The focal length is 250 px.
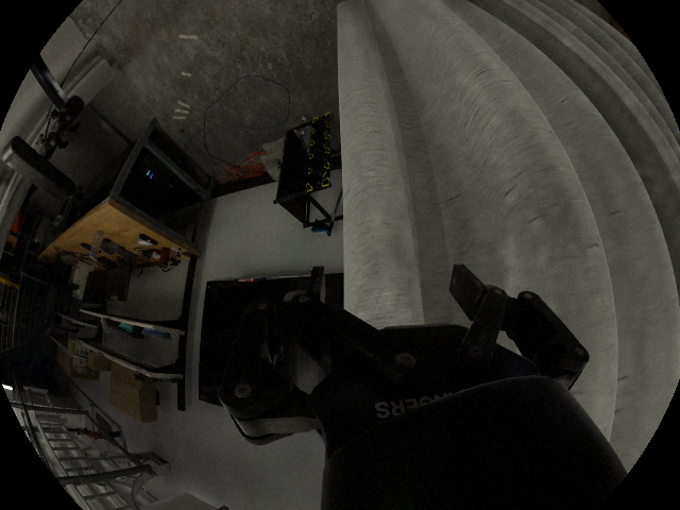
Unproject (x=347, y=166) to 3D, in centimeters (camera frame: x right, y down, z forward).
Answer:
(0.9, -9.7, 26.1)

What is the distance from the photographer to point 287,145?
1.52 m

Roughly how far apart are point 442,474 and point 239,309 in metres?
1.69

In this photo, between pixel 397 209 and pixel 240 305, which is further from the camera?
pixel 240 305

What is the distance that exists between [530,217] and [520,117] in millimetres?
110

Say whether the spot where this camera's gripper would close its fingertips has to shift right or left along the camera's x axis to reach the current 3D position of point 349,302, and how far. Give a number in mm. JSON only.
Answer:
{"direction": "left", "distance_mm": 25}

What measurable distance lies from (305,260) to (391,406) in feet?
5.08

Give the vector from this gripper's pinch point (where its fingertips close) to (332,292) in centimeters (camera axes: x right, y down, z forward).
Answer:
(-7.8, 20.2, 122.9)

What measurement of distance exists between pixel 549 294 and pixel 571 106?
1.086 ft

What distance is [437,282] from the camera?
276mm

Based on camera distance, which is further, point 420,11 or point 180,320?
point 180,320

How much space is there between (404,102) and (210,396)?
1.90m

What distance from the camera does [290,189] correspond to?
4.989 feet

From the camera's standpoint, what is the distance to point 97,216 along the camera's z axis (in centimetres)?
110.2

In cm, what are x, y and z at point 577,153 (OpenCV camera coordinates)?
(33.8, -14.5, 21.8)

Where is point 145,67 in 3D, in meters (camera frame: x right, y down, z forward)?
(-1.238, -1.191, 0.908)

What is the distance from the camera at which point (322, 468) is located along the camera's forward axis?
3.498ft

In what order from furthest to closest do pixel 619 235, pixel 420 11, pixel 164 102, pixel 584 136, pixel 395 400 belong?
pixel 164 102, pixel 420 11, pixel 584 136, pixel 619 235, pixel 395 400

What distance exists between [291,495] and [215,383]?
919mm

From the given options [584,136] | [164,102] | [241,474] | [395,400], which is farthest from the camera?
[164,102]

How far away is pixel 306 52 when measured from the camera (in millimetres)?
1057

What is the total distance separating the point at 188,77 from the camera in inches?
42.51

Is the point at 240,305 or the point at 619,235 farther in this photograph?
the point at 240,305

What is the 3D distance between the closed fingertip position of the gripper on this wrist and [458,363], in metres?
0.10

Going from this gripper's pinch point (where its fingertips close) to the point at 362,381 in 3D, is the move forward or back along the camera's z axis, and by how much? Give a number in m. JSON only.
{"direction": "back", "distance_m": 0.099}

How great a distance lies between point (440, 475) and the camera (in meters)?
0.03

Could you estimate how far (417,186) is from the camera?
320 mm
